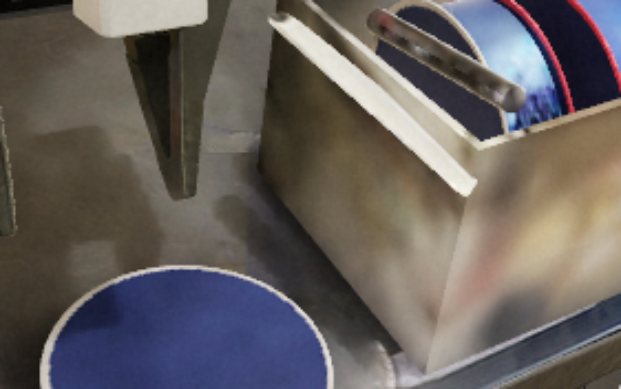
Q: Please report the distance between the lens and the spot at pixel (390, 162).
1) 17.6 cm
2) 31.8 cm
3) 57.6 cm
4) 9.7 cm
A: 3
Q: What depth does the camera see the spot at pixel (182, 29) at?
1) 31.4 cm
2) 54.7 cm
3) 166.9 cm
4) 95.6 cm
A: 2
Q: What's the depth of the spot at pixel (54, 374) in this frame?
1) 99.9 cm
2) 16.4 cm
3) 54.7 cm
4) 30.0 cm
A: 3
Q: How far is the spot at pixel (438, 250) located from the spot at pixel (390, 162)?
1) 3.7 cm
2) 2.6 cm
A: 1
Q: Using depth, how far is the spot at pixel (9, 191) from the spot at pixel (87, 363)?
1) 13.5 cm
2) 3.0 cm
3) 6.3 cm
A: 3
